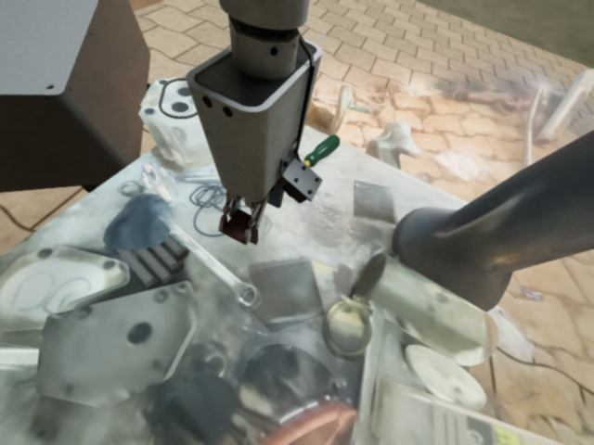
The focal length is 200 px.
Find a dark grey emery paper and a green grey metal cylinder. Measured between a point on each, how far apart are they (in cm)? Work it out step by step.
Dark grey emery paper: at (279, 283), depth ~ 27.2 cm
Green grey metal cylinder: at (426, 307), depth ~ 21.7 cm
Offset across the image ~ 16.7 cm
Depth offset = 27.2 - 21.7 = 5.5 cm
Straight-line distance = sqrt(offset across the image**2 + depth offset**2) = sqrt(16.7**2 + 5.5**2) = 17.6 cm
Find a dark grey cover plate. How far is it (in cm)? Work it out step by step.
Position in the image: (94, 346)
Edge pixels: (105, 301), (129, 397)
Size in the image = sqrt((129 - 105)**2 + (397 - 301)**2) = 99 px
True size ~ 9.7 cm
Distance = focal length * true size / size in the image = 200 * 9.7 / 99 = 19.6 cm
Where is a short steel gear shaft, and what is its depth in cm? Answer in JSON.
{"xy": [164, 188], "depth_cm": 29.3}
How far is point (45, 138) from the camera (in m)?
0.325
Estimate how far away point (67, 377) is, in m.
0.182
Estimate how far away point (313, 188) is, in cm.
17.5
